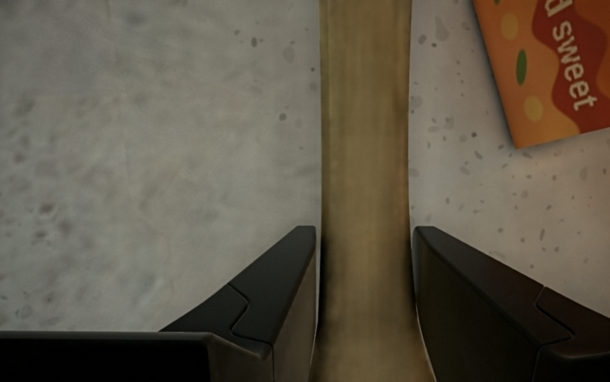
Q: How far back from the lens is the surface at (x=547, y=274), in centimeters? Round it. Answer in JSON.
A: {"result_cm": 16}
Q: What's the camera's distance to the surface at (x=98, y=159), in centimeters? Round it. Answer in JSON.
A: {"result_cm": 14}
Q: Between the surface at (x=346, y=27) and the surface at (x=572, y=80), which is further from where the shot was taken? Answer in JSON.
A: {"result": "surface at (x=572, y=80)"}
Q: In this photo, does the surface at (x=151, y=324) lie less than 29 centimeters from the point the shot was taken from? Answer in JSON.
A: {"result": true}
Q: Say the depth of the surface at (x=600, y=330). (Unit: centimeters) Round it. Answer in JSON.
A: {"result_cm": 6}
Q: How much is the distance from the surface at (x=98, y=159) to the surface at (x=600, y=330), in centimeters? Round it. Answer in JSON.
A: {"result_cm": 12}
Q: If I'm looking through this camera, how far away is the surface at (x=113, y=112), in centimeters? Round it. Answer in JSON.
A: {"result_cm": 14}
